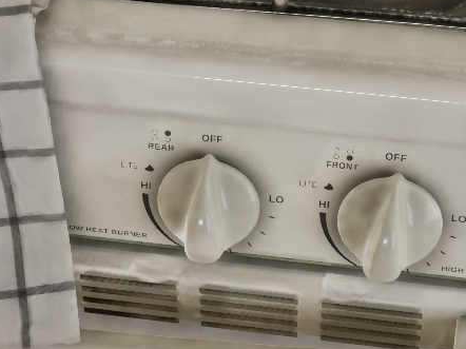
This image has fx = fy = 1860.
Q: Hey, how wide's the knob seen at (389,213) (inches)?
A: 2
